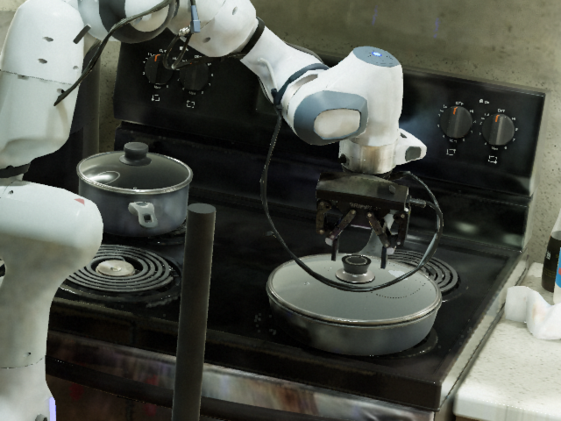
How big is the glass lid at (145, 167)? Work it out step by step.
Real size ≈ 19.3 cm
Edge pixels: (76, 167), (190, 167)
Size in pixels = 190 - 76 = 114 px
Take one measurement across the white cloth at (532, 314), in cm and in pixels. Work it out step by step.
Real size ≈ 5.6 cm
Edge pixels: (527, 327), (541, 296)
Size in pixels = √((541 - 527)² + (327 - 296)²) = 34 px
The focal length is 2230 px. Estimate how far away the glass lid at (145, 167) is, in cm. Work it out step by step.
Distance from the camera = focal length × real size / size in pixels = 2230 × 19.3 / 114 = 377.5 cm
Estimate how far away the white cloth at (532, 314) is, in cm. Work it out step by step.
Distance from the camera = focal length × real size / size in pixels = 2230 × 5.6 / 34 = 367.3 cm
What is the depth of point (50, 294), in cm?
299.7
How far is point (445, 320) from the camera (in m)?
3.54
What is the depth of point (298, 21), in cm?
393.6
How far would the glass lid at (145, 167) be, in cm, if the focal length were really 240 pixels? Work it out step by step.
Distance from the camera = focal length × real size / size in pixels = 240 × 19.3 / 114 = 40.6 cm
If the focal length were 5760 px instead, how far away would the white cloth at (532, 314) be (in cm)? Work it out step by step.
Distance from the camera = focal length × real size / size in pixels = 5760 × 5.6 / 34 = 948.7 cm
